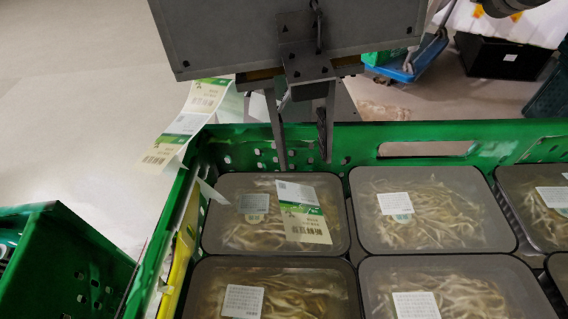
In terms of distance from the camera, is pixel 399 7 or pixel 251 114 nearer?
pixel 399 7

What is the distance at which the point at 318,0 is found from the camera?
0.157 meters

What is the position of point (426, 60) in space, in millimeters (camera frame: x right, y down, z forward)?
(874, -611, 1647)

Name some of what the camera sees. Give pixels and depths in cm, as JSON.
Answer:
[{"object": "blue platform trolley", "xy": [404, 73], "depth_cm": 156.2}, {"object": "white label strip", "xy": [233, 100], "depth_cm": 37.5}]

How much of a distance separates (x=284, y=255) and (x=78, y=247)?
0.778ft

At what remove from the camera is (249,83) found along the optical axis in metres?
0.183

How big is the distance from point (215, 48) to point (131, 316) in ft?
0.660

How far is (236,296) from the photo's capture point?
0.282 metres

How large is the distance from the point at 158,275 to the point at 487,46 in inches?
82.15

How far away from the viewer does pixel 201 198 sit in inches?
14.03

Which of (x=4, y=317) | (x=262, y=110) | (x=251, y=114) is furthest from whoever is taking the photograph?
(x=251, y=114)

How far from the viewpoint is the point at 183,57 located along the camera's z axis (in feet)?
0.540

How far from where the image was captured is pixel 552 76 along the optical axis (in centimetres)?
134.1

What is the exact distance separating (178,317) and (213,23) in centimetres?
28.7

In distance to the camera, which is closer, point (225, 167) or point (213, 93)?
point (213, 93)

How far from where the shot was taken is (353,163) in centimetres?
37.4

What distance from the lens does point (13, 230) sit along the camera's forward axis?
30.9cm

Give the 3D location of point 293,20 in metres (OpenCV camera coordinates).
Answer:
(0.006, -0.083, 0.160)
